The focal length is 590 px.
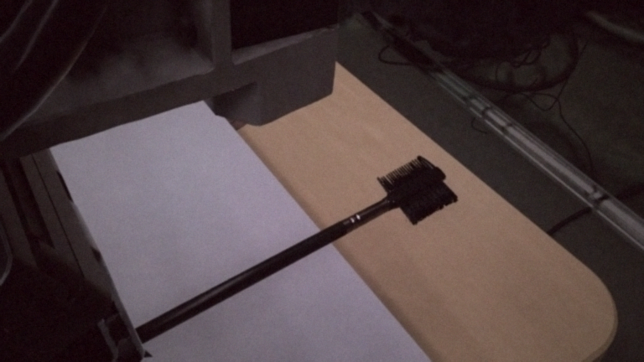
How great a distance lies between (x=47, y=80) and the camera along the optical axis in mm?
81

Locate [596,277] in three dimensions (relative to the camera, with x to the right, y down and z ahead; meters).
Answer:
(0.128, 0.045, 0.275)

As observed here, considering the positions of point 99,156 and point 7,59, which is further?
point 99,156

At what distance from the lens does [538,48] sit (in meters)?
1.661

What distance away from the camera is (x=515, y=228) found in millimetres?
298

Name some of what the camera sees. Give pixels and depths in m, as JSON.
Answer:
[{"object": "black eyebrow brush", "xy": [416, 188], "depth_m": 0.230}]

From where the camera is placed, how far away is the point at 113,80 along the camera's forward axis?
111mm

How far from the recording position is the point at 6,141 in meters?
0.097

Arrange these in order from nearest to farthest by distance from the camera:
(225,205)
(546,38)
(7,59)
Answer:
(7,59)
(225,205)
(546,38)

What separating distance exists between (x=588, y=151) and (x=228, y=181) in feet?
4.108

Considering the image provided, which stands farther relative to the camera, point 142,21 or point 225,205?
point 225,205

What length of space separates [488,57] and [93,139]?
147.9cm

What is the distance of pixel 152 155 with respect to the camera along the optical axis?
319 millimetres

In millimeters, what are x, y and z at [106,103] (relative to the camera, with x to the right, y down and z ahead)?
(-39, -14, 106)

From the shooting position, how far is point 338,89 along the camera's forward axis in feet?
1.272

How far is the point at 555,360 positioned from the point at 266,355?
0.121 m

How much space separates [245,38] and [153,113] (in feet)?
0.084

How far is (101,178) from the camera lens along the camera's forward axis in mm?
309
